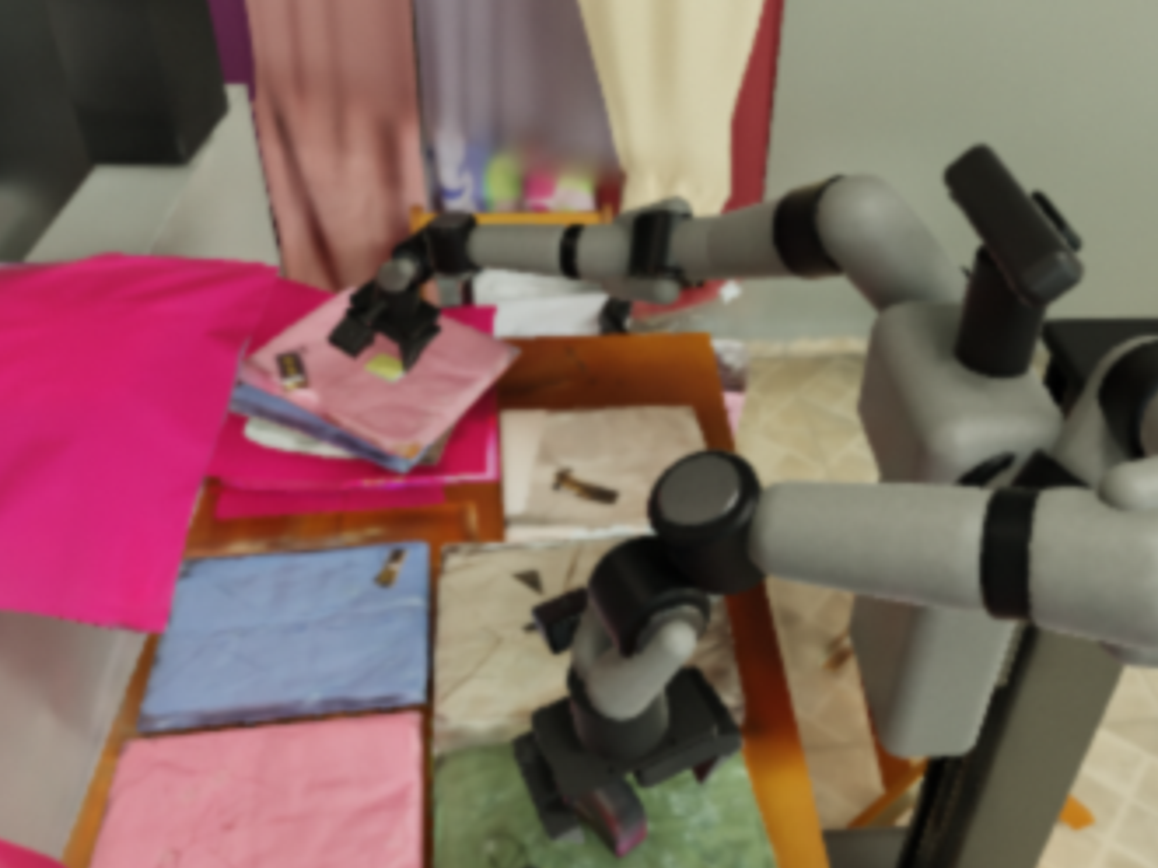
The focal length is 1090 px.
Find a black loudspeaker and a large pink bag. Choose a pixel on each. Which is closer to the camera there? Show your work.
Black loudspeaker: at (110, 64), depth ≈ 131.9 cm
Large pink bag: at (82, 428), depth ≈ 93.2 cm
Compare the depths: 93.2 < 131.9
Answer: large pink bag
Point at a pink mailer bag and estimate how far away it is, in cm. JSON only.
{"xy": [253, 467], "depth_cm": 137.6}
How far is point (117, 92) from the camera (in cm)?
134.0
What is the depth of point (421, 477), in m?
1.40
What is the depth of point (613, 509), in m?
1.34
